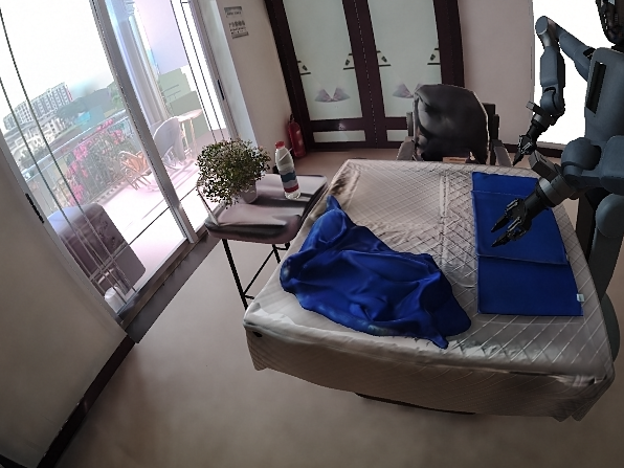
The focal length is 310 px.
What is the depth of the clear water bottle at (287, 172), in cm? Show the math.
Real size ~ 20.5 cm
Opposite edges: (280, 148), (295, 198)
Size in the image = sqrt((295 - 280)**2 + (198 - 148)**2) = 52 px
Distance from the camera = focal length * real size / size in the image = 310 * 20.5 / 52 = 122.2 cm
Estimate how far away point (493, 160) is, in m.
1.581
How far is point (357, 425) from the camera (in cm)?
110.6
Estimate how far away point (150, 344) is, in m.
1.659
